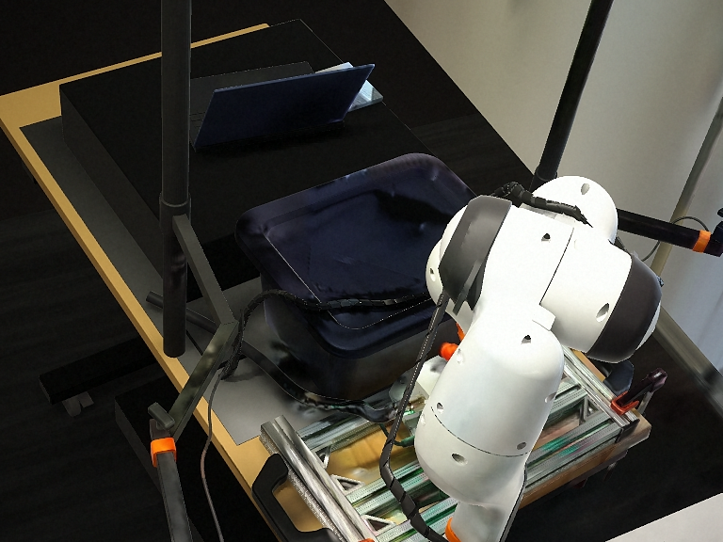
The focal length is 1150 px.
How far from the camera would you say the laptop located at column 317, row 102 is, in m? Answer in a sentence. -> The image puts the laptop located at column 317, row 102 at a depth of 1.91 m.
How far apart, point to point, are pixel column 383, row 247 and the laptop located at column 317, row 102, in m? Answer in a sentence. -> A string stretched from pixel column 383, row 247 to the laptop located at column 317, row 102 would measure 0.32 m.
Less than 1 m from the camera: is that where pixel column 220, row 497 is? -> No.
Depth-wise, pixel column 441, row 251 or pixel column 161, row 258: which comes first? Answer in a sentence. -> In the depth comparison of pixel column 441, row 251 and pixel column 161, row 258, the closer one is pixel column 441, row 251.
